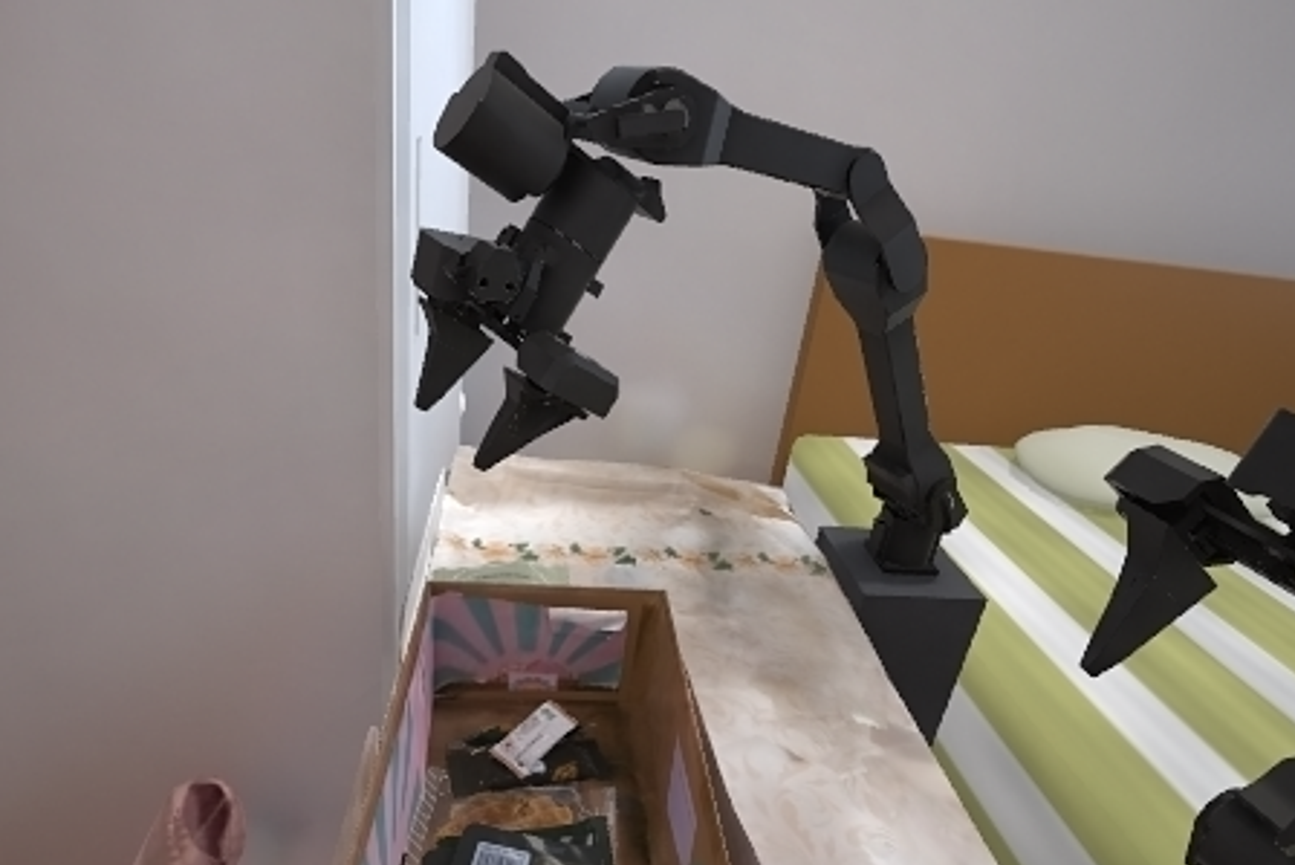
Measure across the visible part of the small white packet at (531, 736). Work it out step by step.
Real span ≈ 5.1 cm
Edge pixels: (505, 763), (560, 708)
Span in the image = sqrt((560 - 505)^2 + (763 - 708)^2) = 78 px
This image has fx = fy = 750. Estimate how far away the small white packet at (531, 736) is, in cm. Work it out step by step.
Distance from the camera = focal length * real span / span in the image = 750 * 5.1 / 78 = 49.0 cm
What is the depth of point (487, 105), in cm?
42.1
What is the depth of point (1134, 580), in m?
0.336
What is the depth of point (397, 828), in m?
0.412
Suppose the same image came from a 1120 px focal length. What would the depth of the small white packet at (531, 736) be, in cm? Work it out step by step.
Distance from the camera = focal length * real span / span in the image = 1120 * 5.1 / 78 = 73.2 cm
